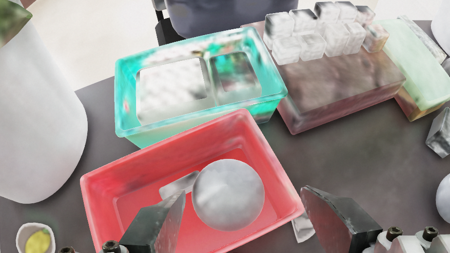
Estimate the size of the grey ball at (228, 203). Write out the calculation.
True size ≈ 5.2 cm
Edge pixels: (228, 159), (228, 232)
Size in the image = 232 - 159 = 73 px
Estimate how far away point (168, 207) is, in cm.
9.5
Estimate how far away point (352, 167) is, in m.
0.225
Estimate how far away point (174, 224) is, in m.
0.101
